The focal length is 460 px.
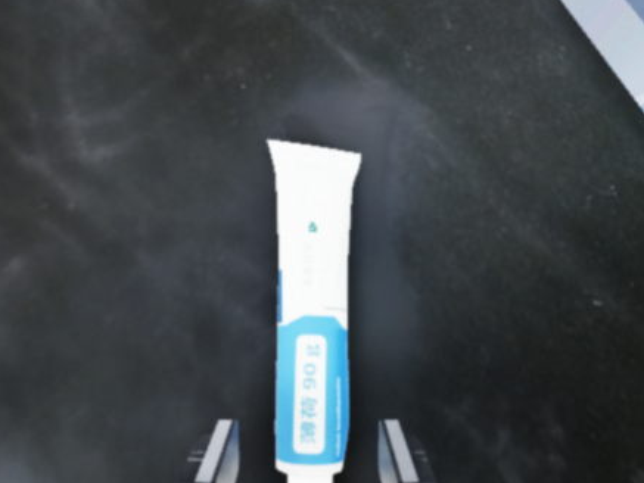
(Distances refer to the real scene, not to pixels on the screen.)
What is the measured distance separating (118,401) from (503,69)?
0.302 meters

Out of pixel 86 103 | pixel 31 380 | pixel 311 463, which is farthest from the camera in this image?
pixel 86 103

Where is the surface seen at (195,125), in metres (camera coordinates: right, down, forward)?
(-0.078, -0.072, 0.281)

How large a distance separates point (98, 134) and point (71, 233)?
63 millimetres

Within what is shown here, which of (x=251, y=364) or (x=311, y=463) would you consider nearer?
(x=311, y=463)

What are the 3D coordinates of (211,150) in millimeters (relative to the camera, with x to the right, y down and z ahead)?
(-68, -55, 278)

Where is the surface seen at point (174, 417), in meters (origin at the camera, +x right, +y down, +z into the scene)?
(-0.080, 0.095, 0.248)

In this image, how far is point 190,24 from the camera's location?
0.294 meters

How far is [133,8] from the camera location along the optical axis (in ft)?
0.971

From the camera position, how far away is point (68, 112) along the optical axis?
0.923ft

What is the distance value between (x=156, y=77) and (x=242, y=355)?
18.1 centimetres

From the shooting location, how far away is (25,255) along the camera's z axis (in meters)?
0.264

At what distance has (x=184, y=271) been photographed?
10.37 inches

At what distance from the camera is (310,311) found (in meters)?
0.233

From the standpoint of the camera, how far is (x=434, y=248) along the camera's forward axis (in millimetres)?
268

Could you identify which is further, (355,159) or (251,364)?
(355,159)

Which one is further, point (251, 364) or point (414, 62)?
point (414, 62)

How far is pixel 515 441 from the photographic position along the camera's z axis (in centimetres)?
24.9

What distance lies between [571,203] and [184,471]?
9.81 inches

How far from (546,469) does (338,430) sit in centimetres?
11.7

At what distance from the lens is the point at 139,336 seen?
256 millimetres

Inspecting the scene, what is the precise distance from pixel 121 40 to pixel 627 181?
32.6 centimetres

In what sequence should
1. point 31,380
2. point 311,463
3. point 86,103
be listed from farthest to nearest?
point 86,103 > point 31,380 > point 311,463
